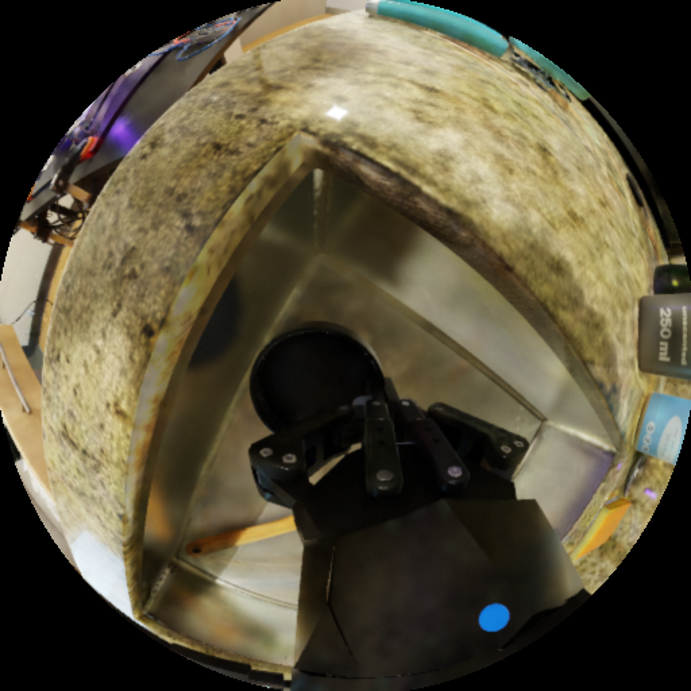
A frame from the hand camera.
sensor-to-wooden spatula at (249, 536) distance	22 cm
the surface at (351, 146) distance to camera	7 cm
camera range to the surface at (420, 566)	3 cm
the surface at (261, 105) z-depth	6 cm
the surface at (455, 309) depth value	16 cm
